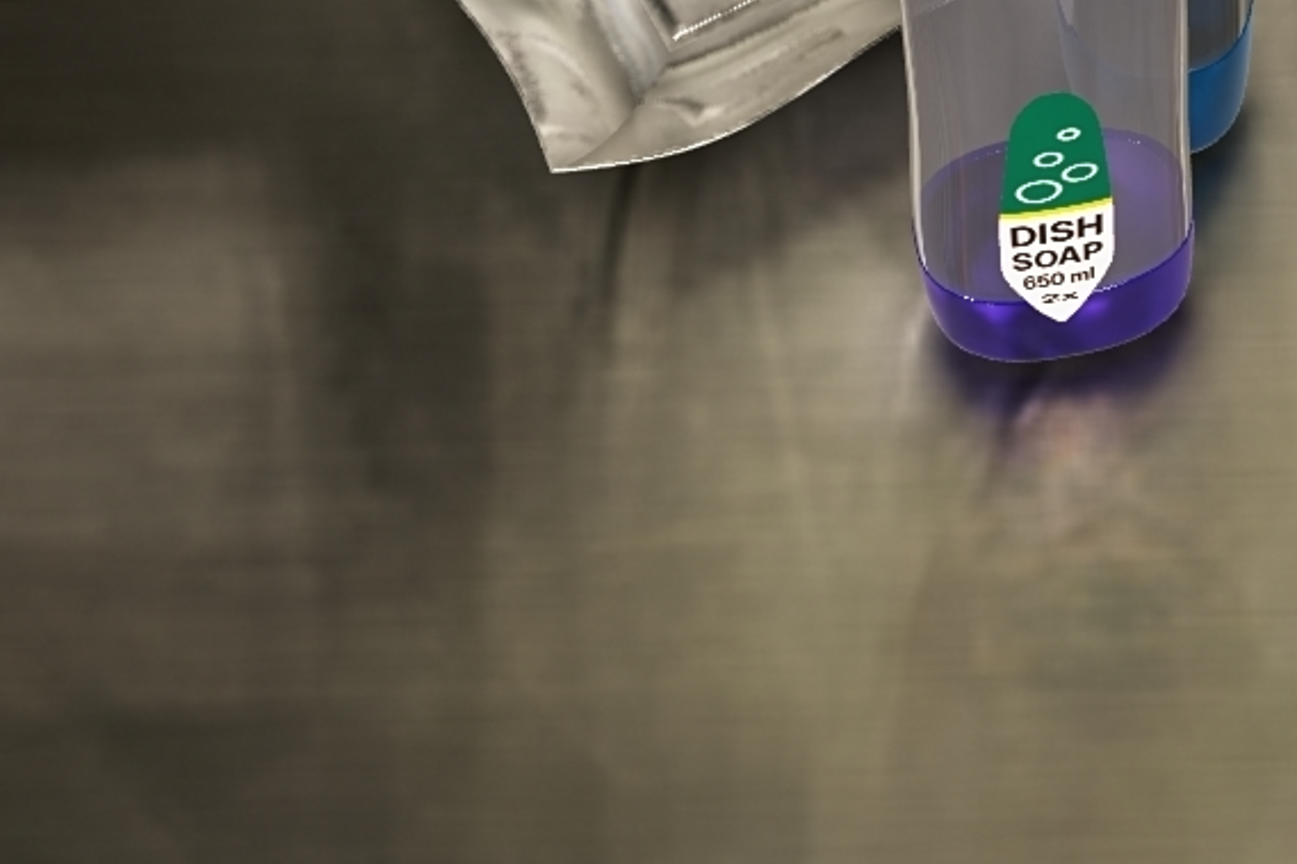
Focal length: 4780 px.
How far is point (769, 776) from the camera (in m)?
1.428
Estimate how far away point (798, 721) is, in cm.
143.5
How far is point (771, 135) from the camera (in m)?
1.526
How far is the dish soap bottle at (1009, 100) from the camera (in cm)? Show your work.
True size ≈ 8.0 cm
Edge pixels: (909, 107), (1187, 89)
Apparent size = √((1187 - 909)² + (107 - 89)²) = 279 px
Depth = focal length × true size / apparent size = 4780 × 8.0 / 279 = 137.1 cm
